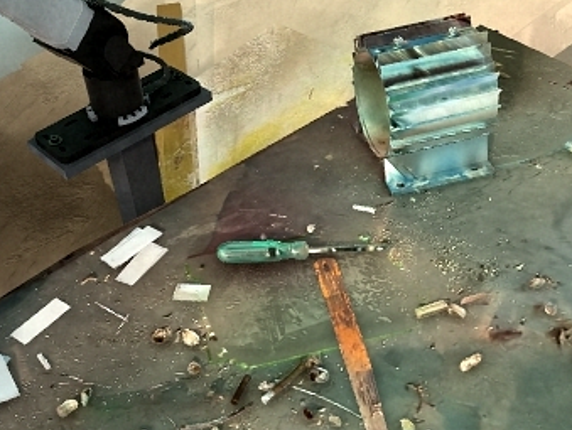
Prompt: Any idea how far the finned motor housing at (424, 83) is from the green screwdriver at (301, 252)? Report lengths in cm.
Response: 20.1

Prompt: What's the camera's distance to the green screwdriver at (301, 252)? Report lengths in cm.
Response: 82.0

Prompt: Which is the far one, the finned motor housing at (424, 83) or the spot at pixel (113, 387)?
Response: finned motor housing at (424, 83)

